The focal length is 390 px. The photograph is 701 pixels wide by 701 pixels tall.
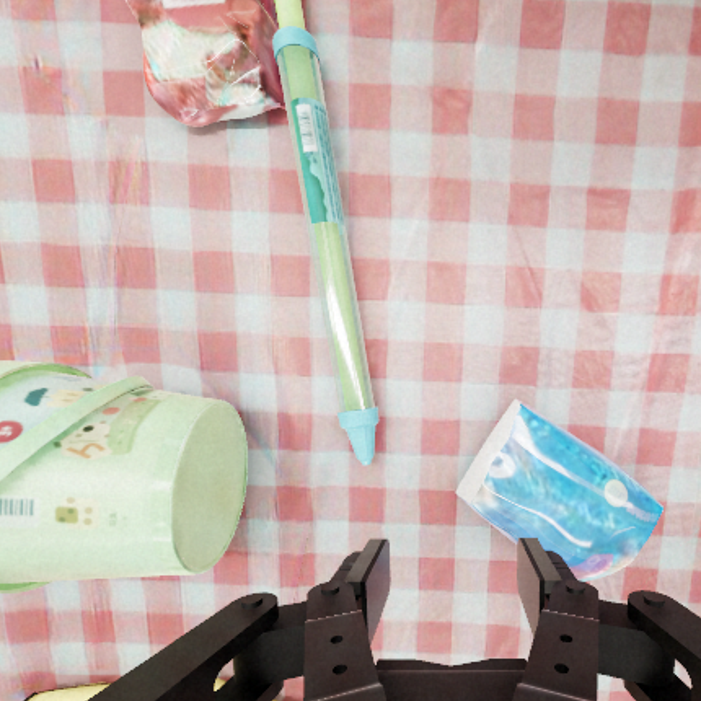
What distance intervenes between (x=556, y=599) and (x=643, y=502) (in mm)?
205

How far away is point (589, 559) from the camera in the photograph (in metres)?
0.214

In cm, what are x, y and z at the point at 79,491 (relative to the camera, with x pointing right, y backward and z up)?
(-13.3, -23.9, -8.4)

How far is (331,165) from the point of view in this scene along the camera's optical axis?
33.4 centimetres

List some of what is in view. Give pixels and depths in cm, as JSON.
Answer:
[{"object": "red pouch", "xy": [229, 26], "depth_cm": 34.7}, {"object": "blue plastic pack", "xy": [517, 483], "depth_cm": 23.2}]

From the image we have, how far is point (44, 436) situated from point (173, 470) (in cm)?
6.1

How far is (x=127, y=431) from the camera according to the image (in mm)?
256

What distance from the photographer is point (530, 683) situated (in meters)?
0.047

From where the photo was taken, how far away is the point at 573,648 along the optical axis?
5.3cm

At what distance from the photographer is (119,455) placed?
246 millimetres

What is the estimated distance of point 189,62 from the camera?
35.2 centimetres

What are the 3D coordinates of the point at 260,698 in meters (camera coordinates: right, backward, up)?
(-0.021, -0.085, -0.085)

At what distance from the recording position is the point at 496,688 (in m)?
0.053
